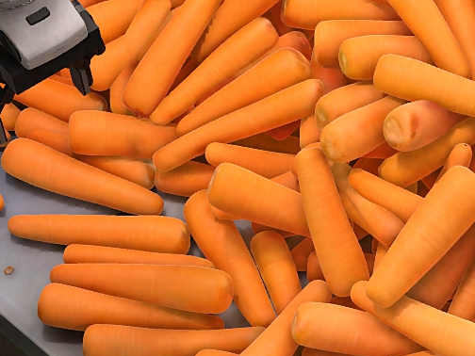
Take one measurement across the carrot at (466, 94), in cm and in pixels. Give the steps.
Real span ≈ 3.5 cm
Opposite edges: (461, 113), (470, 80)
Apparent span = √((470 - 461)² + (113 - 80)²) = 34 px
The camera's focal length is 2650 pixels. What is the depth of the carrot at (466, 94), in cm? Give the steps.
Depth = focal length × real span / apparent span = 2650 × 3.5 / 34 = 272.8 cm
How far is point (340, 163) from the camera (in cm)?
268.1
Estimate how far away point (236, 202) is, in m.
2.668
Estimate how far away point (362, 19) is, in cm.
277.5
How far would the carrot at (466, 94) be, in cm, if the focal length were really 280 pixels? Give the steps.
Depth = focal length × real span / apparent span = 280 × 3.5 / 34 = 28.8 cm
